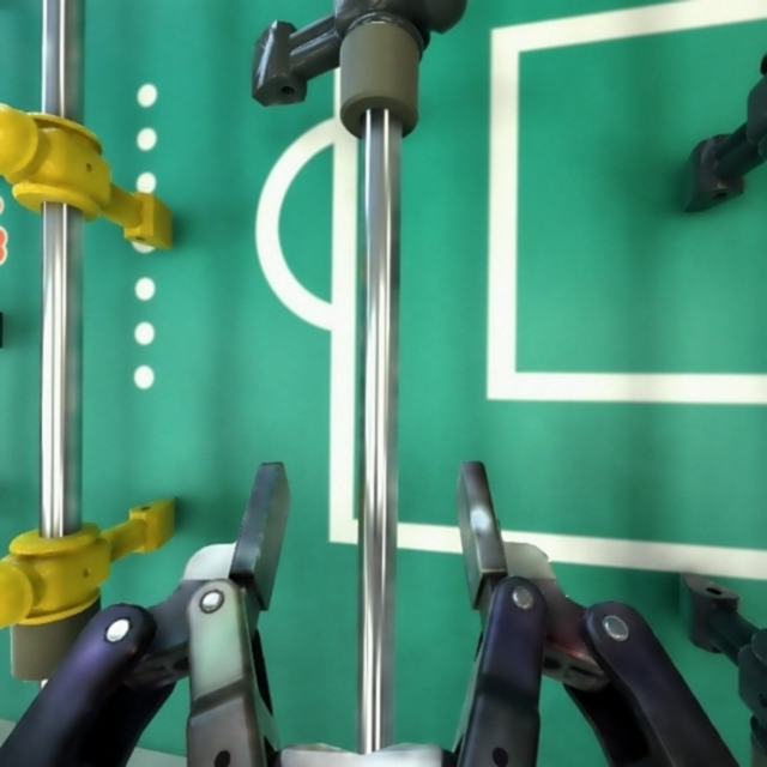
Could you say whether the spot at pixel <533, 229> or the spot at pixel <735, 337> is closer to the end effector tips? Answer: spot at pixel <533, 229>
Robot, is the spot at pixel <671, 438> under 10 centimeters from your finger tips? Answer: no
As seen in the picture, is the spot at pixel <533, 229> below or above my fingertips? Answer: above
